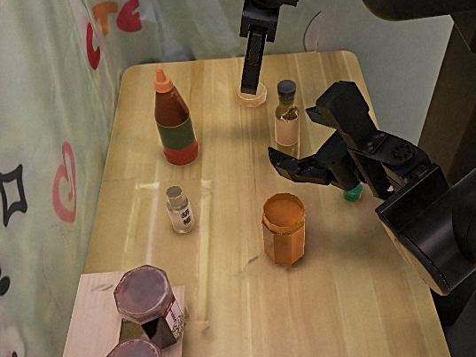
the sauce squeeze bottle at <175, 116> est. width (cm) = 6.2
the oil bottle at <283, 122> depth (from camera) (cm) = 83.9
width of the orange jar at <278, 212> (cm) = 6.5
